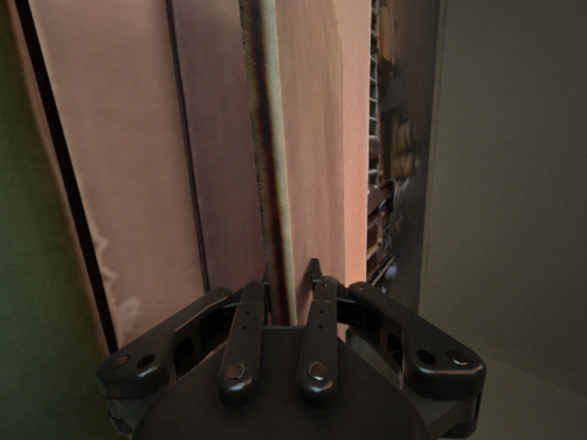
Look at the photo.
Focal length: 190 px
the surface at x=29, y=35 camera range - 6.1in
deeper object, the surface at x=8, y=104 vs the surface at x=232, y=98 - the surface at x=232, y=98
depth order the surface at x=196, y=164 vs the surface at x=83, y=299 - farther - the surface at x=196, y=164
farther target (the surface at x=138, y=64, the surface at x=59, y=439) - the surface at x=138, y=64
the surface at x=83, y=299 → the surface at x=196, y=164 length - 5.5in
